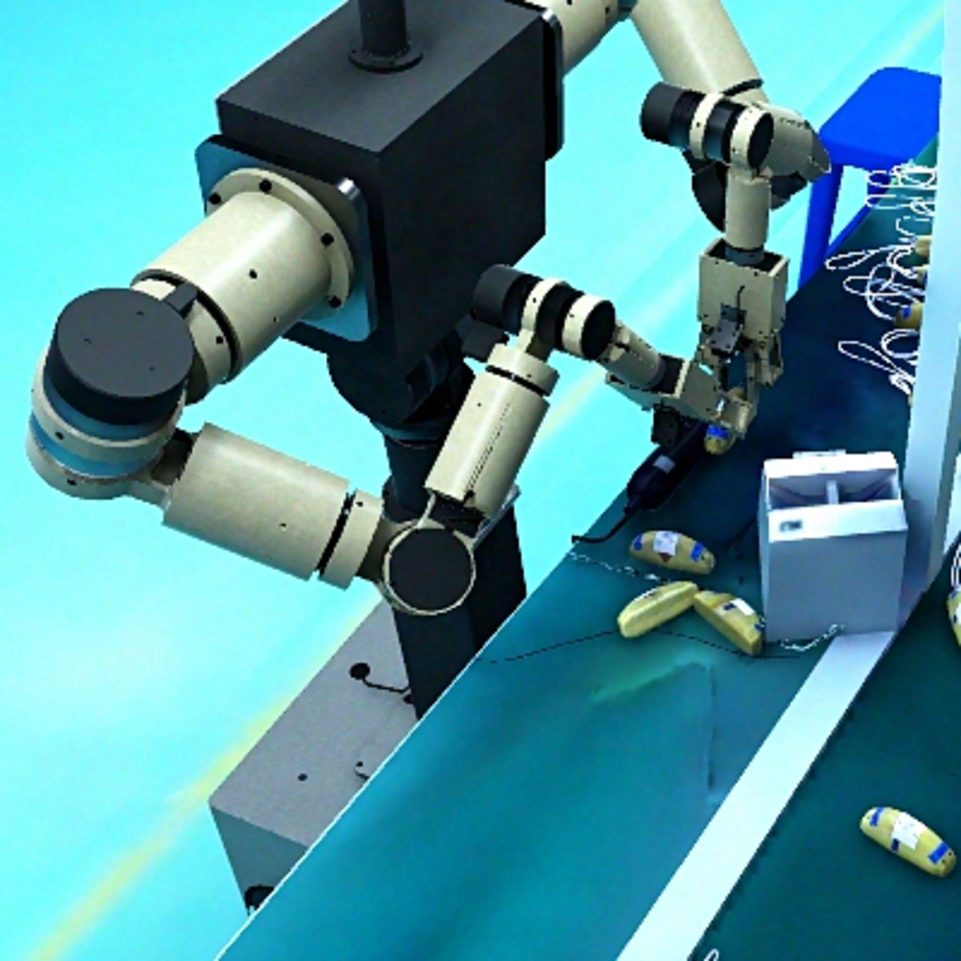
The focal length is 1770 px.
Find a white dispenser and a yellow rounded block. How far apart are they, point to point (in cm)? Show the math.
White dispenser: at (822, 517), depth ≈ 170.0 cm
Yellow rounded block: at (878, 827), depth ≈ 158.3 cm
Offset in the image plane ≈ 27.7 cm
Depth offset = 170.0 - 158.3 = 11.7 cm
Total distance = √(offset in the image plane² + depth offset²) = √(27.7² + 11.7²) = 30.1 cm
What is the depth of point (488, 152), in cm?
173.5
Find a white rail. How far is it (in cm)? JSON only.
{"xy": [726, 846], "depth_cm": 158.7}
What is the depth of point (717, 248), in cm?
177.6
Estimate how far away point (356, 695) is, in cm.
239.5
